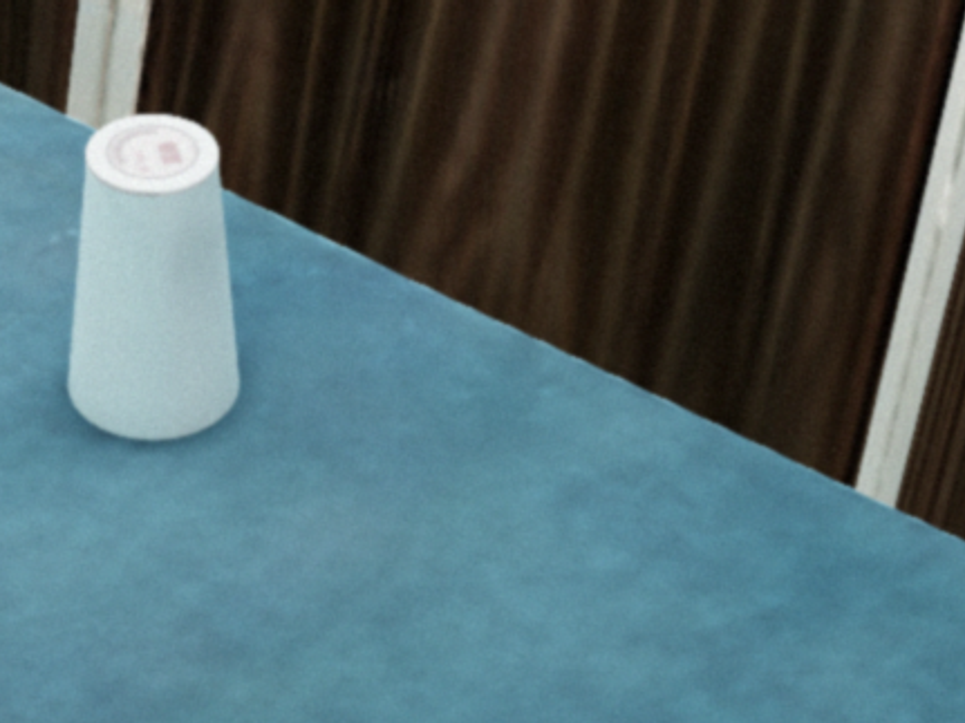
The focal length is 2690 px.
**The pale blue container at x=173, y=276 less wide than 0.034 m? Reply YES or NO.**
NO

